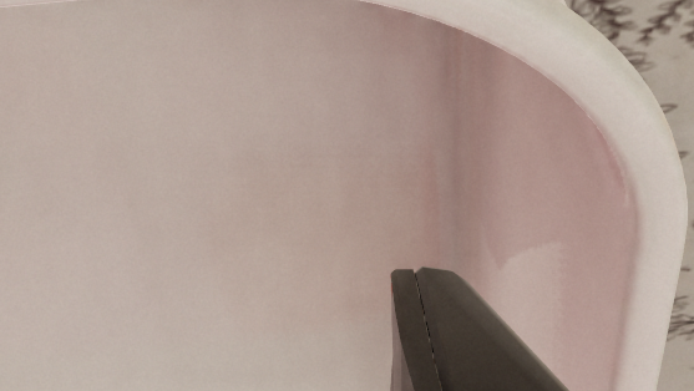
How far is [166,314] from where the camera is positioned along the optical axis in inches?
10.70

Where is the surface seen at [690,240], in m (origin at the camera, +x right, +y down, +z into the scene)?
(0.062, 0.008, 0.270)

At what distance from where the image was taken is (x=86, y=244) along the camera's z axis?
25.5cm

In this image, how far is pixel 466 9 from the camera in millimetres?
131

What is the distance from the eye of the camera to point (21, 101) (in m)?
0.227

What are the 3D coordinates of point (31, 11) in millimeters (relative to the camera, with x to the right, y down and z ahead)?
(-46, -27, 213)

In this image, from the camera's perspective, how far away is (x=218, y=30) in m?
0.218

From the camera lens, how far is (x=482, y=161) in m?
0.237

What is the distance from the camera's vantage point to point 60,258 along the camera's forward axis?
0.257 metres

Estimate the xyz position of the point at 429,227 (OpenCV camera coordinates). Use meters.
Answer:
(0.014, 0.006, 0.257)

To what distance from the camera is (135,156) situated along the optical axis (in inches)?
9.37

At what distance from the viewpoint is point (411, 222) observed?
10.07 inches
